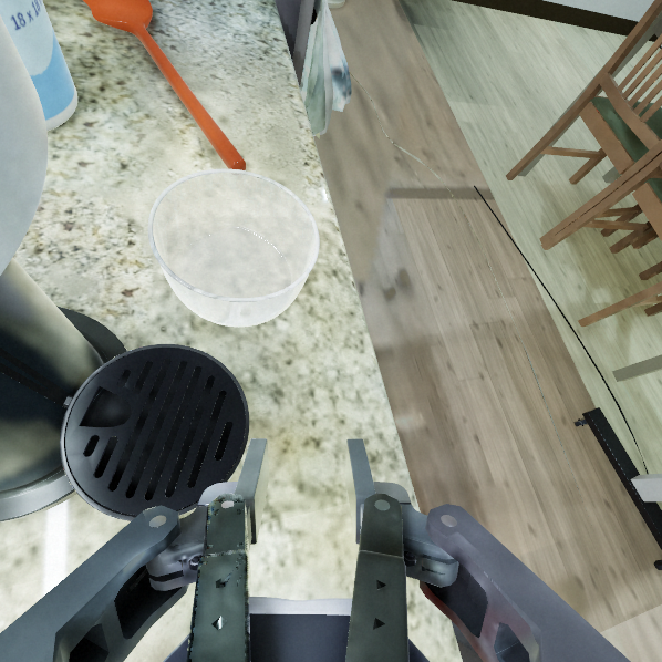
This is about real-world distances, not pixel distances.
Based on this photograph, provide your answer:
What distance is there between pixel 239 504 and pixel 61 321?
137mm

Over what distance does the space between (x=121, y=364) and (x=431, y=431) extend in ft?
3.992

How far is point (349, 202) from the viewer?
1.644 metres

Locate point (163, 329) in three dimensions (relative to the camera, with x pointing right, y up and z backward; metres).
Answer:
(-0.132, 0.000, -0.266)

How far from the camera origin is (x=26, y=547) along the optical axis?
0.612 feet

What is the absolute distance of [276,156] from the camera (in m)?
0.382

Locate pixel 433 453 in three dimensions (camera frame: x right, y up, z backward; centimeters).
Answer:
(35.6, -43.6, -121.0)

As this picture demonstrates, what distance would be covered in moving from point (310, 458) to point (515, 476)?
1286 mm

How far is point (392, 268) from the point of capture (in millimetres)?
1536

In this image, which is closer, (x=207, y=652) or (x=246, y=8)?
(x=207, y=652)

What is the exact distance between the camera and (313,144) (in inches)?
16.00

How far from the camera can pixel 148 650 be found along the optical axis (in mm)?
181

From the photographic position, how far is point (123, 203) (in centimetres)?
30.7

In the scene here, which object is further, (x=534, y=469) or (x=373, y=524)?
(x=534, y=469)

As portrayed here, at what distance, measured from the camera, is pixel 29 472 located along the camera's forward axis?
174 mm

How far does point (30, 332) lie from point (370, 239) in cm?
152.3

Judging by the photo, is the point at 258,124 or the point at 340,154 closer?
the point at 258,124

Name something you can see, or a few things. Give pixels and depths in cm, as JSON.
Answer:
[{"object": "clear bowl", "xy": [235, 245], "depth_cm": 31.5}, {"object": "black slotted disc", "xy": [142, 406], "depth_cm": 17.1}, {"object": "orange spatula", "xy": [113, 3], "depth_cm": 40.2}]
